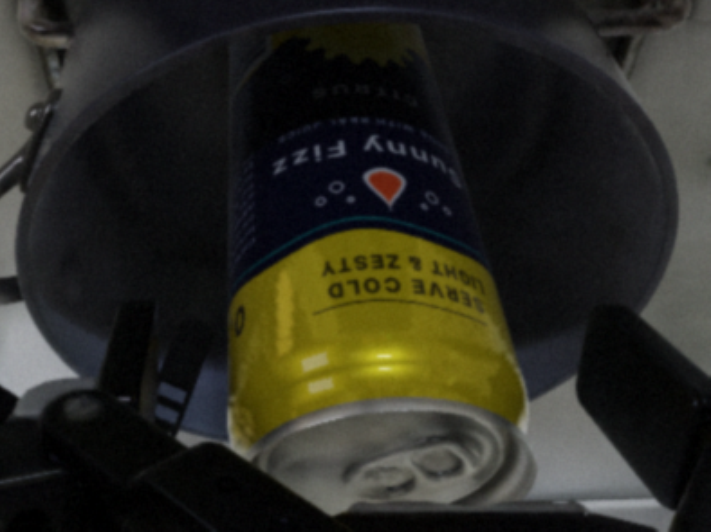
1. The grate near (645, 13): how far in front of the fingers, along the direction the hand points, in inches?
3.8 in
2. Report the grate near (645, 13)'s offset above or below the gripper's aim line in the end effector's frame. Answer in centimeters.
up: 5.5 cm
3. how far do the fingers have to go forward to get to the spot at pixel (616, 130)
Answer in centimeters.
5.2 cm
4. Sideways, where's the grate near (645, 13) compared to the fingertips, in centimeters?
right: 10.3 cm
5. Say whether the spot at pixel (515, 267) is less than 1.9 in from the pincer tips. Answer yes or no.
no
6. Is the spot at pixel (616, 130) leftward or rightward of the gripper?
right
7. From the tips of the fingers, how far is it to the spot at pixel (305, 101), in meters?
0.049 m
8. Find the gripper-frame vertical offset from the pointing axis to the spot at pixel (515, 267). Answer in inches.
down: 1.1 in
